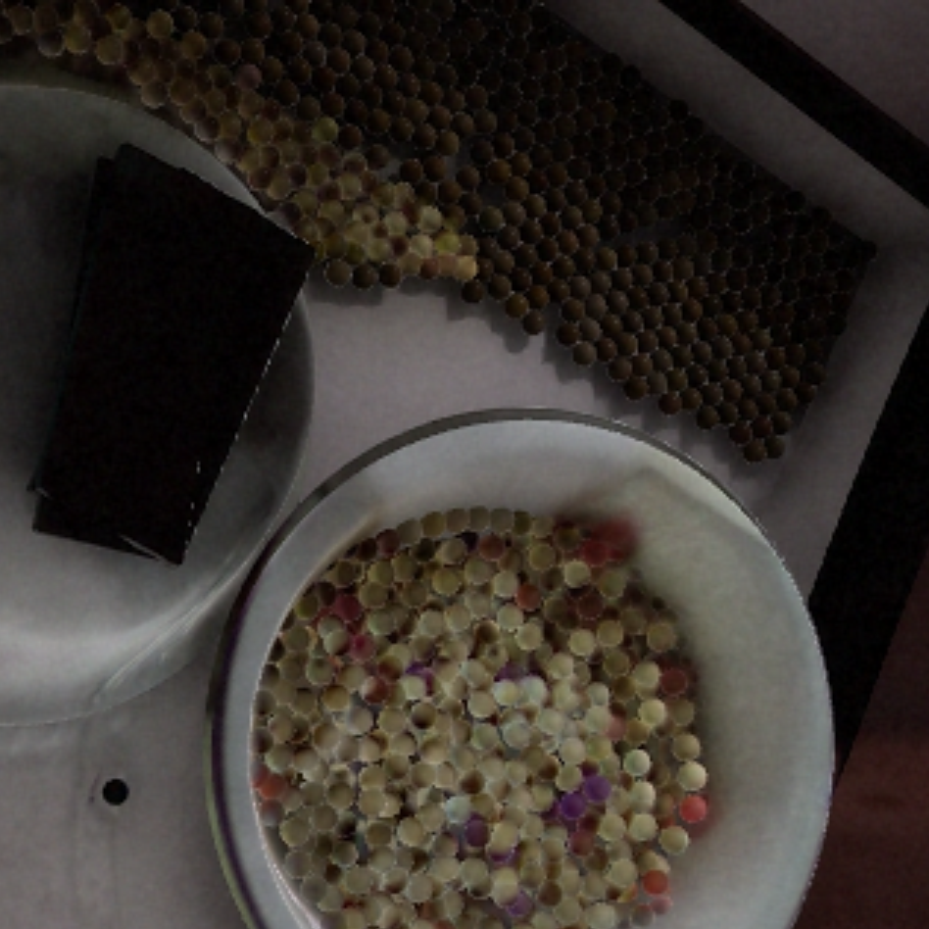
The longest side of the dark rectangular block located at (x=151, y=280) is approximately 5 centimeters.
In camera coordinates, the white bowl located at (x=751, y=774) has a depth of 37 centimeters.
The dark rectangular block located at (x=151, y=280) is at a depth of 32 centimeters.
